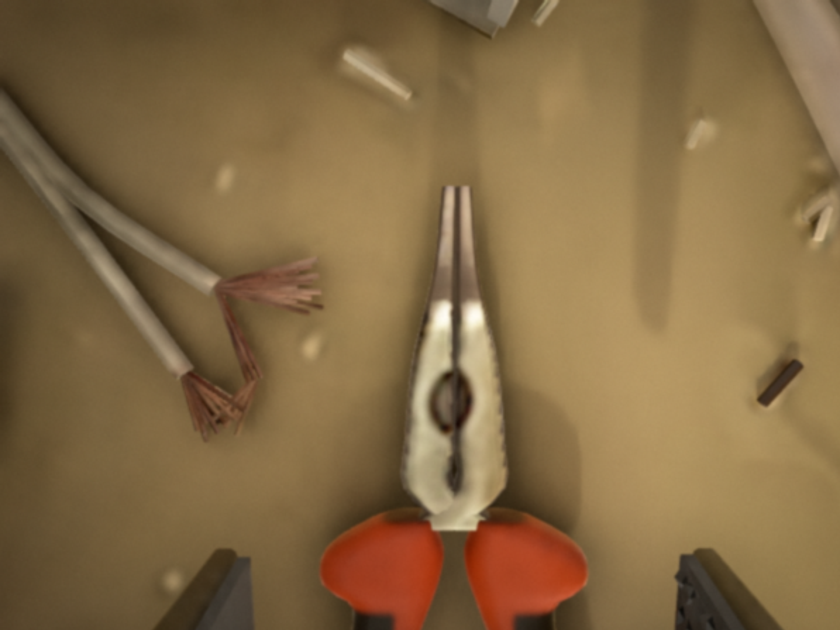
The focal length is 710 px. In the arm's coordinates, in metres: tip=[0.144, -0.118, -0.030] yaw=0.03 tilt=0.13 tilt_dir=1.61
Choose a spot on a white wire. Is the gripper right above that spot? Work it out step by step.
White wire: pixel (64, 183)
Where the gripper would land: (461, 546)
Gap right in the image ≈ -0.081 m
Gap up in the image ≈ 0.076 m
Image right, in the arm's axes = (cos(yaw), sin(yaw)) = (cos(0.03), sin(0.03)) = (1.000, 0.030)
Image up, in the arm's axes = (-sin(yaw), cos(yaw)) = (-0.030, 1.000)
Move = gap right × image right + gap up × image up = -0.081 × (1.000, 0.030) + 0.076 × (-0.030, 1.000) = (-0.083, 0.074) m
New position = tip + move = (0.144, -0.118) + (-0.083, 0.074) = (0.061, -0.044) m
Length of the move = √((-0.083)² + 0.074²) = 0.111 m
Lined up (within 0.02 m)? 0.111 ≥ 0.02, so no
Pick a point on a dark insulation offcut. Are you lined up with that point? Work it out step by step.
Dark insulation offcut: pixel (792, 367)
Where the gripper would land: (461, 546)
Gap right in the image ≈ 0.068 m
Gap up in the image ≈ 0.040 m
Image right, in the arm's axes = (cos(yaw), sin(yaw)) = (cos(0.03), sin(0.03)) = (1.000, 0.030)
Image up, in the arm's axes = (-sin(yaw), cos(yaw)) = (-0.030, 1.000)
Move = gap right × image right + gap up × image up = 0.068 × (1.000, 0.030) + 0.040 × (-0.030, 1.000) = (0.067, 0.042) m
New position = tip + move = (0.144, -0.118) + (0.067, 0.042) = (0.211, -0.076) m
Length of the move = √(0.067² + 0.042²) = 0.079 m
Lined up (within 0.02 m)? 0.079 ≥ 0.02, so no
